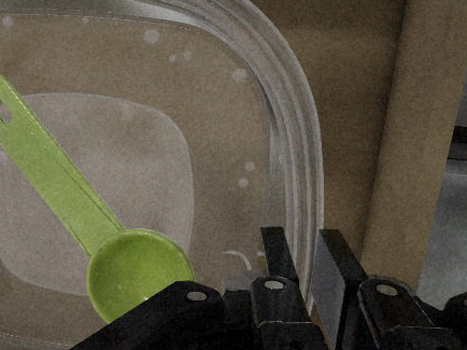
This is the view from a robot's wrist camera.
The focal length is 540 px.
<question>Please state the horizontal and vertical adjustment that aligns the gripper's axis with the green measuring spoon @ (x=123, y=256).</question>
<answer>Left: 61 mm and down: 19 mm.</answer>
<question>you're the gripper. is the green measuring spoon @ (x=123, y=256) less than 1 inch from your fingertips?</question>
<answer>No.</answer>
